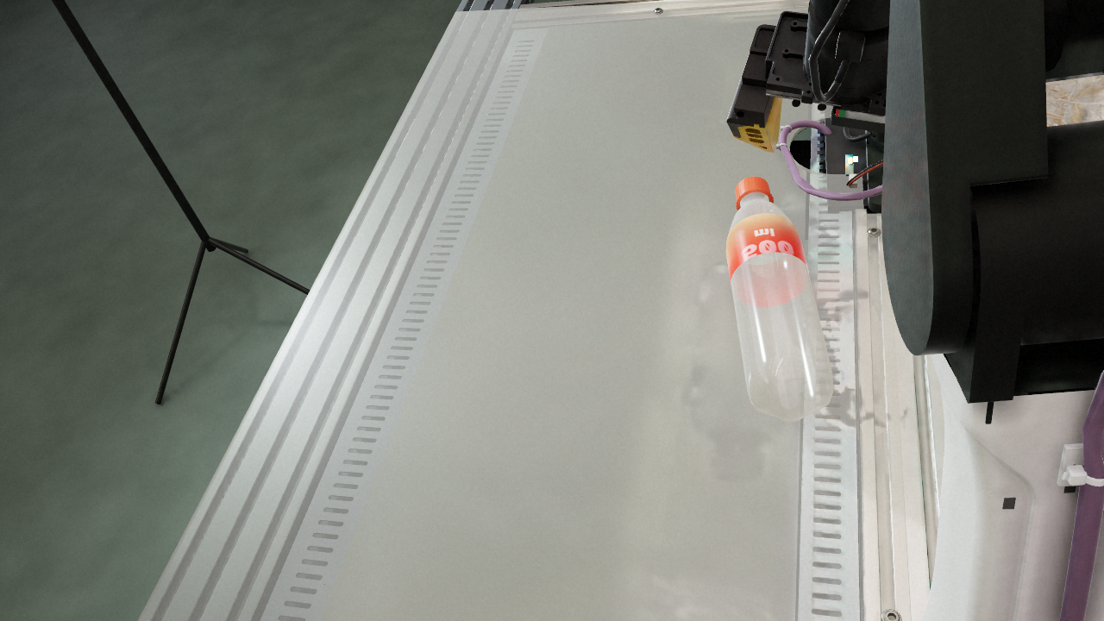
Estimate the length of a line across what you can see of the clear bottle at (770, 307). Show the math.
True size ≈ 6.0 cm
Edge pixels: (735, 313), (814, 300)
Apparent size = √((814 − 735)² + (313 − 300)²) = 80 px
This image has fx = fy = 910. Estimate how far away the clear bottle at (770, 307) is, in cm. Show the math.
Distance = focal length × true size / apparent size = 910 × 6.0 / 80 = 68.2 cm
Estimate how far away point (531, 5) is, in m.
1.196
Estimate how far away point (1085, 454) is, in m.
0.262
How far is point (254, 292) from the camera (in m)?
2.121
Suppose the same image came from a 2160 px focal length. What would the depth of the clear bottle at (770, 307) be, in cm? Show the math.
Distance = focal length × true size / apparent size = 2160 × 6.0 / 80 = 162.0 cm
